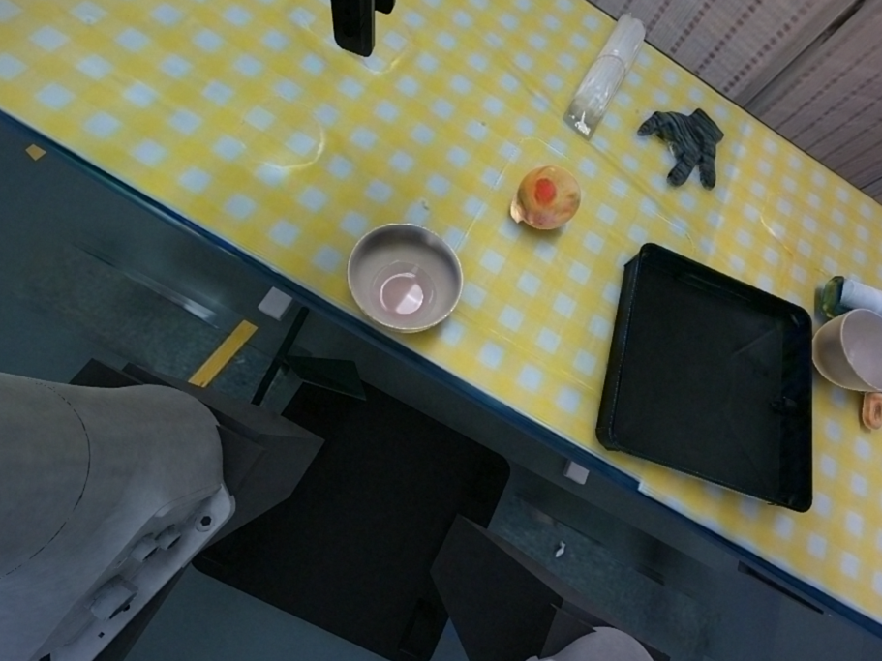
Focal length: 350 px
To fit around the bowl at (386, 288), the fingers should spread 11.6 centimeters.
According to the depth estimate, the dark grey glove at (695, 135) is 56.0 centimeters from the camera.
